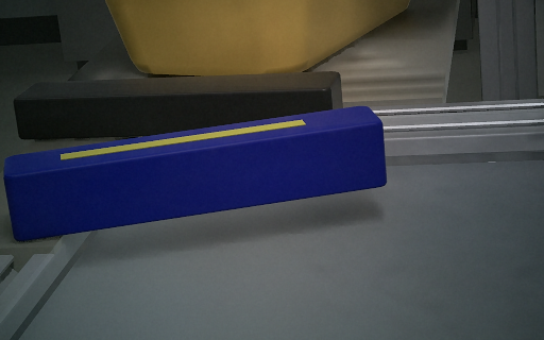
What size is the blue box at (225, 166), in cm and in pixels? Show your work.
Actual size ≈ 16.8 cm
Edges: (7, 200), (384, 143)
Apparent size = √((384 − 7)² + (200 − 143)²) = 381 px
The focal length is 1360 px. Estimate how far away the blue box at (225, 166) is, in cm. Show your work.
Depth = focal length × actual size / apparent size = 1360 × 16.8 / 381 = 60.0 cm
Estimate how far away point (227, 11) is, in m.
0.79
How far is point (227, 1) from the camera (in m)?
0.79
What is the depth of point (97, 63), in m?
0.90
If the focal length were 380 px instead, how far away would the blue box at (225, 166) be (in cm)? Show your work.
Depth = focal length × actual size / apparent size = 380 × 16.8 / 381 = 16.8 cm
